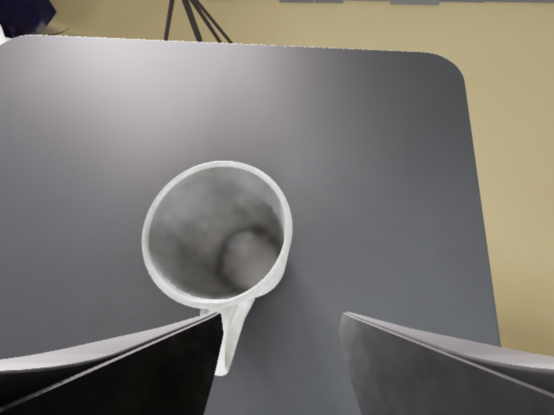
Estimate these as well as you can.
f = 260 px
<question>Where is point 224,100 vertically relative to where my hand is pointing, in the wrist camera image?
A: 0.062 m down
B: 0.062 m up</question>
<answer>B: 0.062 m up</answer>
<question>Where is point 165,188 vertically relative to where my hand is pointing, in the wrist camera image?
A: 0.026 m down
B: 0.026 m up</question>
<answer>B: 0.026 m up</answer>
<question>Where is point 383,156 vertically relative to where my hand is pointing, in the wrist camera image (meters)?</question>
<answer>0.008 m up</answer>
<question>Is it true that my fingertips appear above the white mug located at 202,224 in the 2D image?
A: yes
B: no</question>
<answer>B: no</answer>
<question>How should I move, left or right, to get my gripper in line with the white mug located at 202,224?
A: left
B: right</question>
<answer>A: left</answer>
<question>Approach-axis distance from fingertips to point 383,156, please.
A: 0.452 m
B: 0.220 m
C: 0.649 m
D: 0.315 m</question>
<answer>B: 0.220 m</answer>
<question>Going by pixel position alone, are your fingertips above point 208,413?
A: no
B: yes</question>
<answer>B: yes</answer>
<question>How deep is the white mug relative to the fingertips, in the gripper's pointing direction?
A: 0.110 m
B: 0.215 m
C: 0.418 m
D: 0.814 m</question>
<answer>A: 0.110 m</answer>
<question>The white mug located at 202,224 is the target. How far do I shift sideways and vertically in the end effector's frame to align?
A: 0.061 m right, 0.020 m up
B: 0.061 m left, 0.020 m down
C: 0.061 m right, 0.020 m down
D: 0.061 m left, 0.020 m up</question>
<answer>B: 0.061 m left, 0.020 m down</answer>
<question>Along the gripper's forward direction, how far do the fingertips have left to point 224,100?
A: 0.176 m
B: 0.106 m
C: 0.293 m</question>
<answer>C: 0.293 m</answer>
